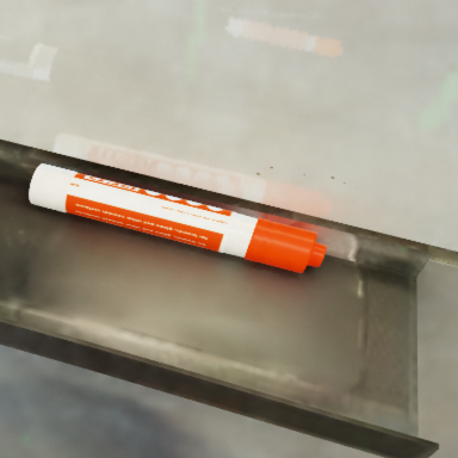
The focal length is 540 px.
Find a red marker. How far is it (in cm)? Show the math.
Position in the image: (159, 218)
Endpoints: (31, 182), (251, 238)
Span in the image = sqrt((251 - 31)^2 + (238 - 182)^2) = 227 px
Physical span: about 9.2 cm
Depth = focal length * physical span / span in the image = 540 * 9.2 / 227 = 21.9 cm
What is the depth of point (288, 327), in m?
0.204
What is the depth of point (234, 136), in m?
0.198
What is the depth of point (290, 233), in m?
0.211
